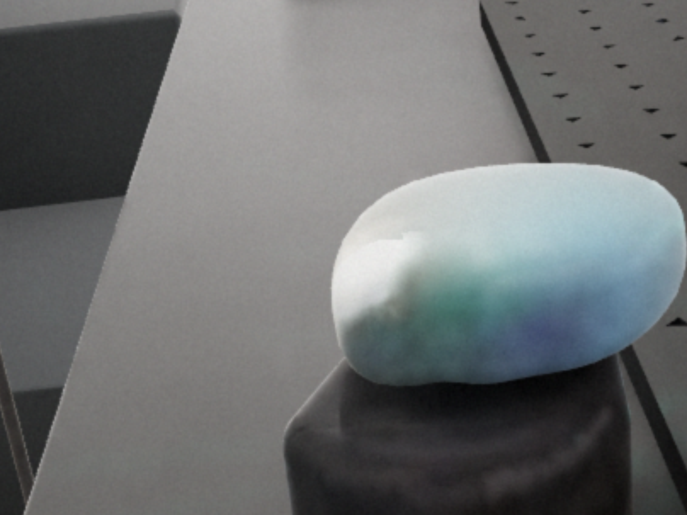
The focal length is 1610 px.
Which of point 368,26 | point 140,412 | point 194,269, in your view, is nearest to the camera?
point 140,412

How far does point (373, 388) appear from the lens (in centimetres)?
30.0

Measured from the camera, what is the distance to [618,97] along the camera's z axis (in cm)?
52.5

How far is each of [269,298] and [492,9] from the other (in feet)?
0.822

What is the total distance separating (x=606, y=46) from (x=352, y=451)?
0.336 m

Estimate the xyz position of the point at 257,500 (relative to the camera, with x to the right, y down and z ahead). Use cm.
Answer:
(-1.8, 5.1, 33.9)

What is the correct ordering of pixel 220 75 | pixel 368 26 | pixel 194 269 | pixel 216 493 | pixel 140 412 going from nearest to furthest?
pixel 216 493 → pixel 140 412 → pixel 194 269 → pixel 220 75 → pixel 368 26

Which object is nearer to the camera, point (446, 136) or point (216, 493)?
point (216, 493)

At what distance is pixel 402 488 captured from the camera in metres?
0.271

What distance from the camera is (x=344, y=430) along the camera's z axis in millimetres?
286

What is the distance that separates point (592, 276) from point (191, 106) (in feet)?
1.150

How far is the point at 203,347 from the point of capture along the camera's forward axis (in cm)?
41.0

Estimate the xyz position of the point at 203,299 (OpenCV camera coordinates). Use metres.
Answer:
(-0.038, 0.012, 0.438)

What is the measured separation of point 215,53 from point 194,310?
25.6cm

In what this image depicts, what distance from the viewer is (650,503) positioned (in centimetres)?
32.1

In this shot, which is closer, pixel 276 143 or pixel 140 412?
pixel 140 412

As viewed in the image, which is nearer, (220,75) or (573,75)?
(573,75)

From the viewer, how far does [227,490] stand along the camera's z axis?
34.4 cm

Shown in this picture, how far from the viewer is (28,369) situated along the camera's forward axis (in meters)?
1.630

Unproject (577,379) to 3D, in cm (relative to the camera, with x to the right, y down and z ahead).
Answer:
(4.3, 2.2, 29.4)

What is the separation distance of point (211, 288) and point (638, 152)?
0.440 feet

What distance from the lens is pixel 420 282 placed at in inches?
10.77

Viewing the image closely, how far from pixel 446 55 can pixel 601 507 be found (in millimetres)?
368
